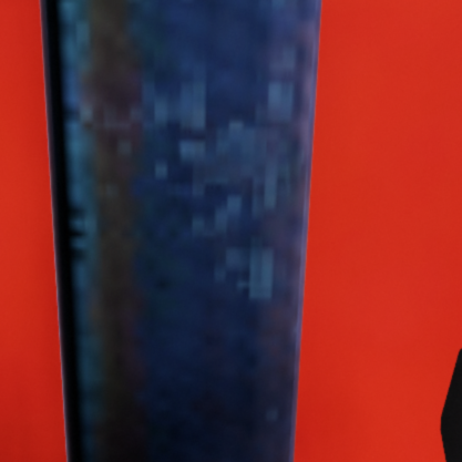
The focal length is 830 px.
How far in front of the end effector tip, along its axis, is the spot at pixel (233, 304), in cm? It's 1.1 centimetres.
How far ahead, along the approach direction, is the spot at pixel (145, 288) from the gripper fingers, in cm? That'd be 1.1 centimetres.
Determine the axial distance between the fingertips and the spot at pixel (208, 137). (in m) 0.017 metres along the approach axis.
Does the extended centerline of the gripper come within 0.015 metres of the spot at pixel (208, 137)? No
